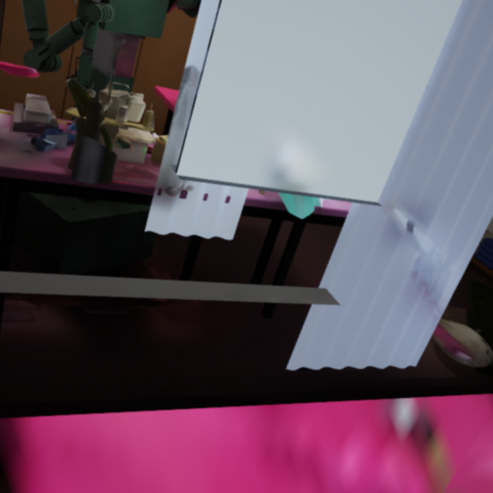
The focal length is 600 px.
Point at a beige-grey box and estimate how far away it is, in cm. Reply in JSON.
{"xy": [38, 113], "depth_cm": 188.7}
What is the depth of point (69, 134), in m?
1.94
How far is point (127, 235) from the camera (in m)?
2.67
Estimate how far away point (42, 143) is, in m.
1.78
